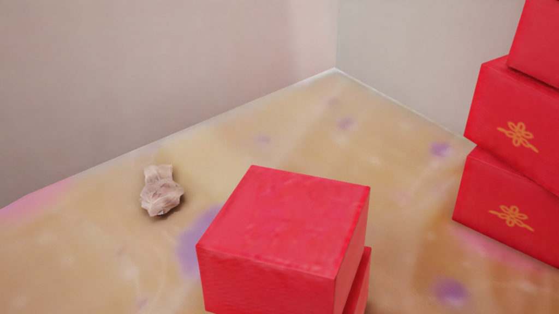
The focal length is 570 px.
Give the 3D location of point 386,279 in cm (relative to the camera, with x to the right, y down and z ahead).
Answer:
(6.8, 7.8, 36.3)

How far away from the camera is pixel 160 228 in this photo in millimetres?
403

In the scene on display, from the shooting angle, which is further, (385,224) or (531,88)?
(385,224)

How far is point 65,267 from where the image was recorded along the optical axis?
375 millimetres

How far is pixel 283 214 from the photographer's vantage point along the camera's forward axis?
27.7cm

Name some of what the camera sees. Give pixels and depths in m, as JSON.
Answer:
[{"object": "red box", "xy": [485, 210], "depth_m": 0.383}, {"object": "crumpled wrapper", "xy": [167, 191], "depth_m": 0.413}]

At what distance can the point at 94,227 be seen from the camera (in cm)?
40.5

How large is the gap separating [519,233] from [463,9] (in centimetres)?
17.7

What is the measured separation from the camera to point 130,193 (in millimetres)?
433

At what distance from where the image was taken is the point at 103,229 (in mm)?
403

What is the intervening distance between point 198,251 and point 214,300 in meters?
0.032

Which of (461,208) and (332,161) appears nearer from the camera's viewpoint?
(461,208)

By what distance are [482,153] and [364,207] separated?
13.0 centimetres

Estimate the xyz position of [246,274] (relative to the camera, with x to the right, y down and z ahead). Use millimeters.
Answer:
(-15, 53, 261)

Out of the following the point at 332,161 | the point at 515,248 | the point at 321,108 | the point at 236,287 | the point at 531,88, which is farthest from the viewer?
the point at 321,108

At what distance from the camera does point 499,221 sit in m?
0.380

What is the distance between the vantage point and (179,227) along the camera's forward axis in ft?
1.324

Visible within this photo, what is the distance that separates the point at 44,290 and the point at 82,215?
0.226ft
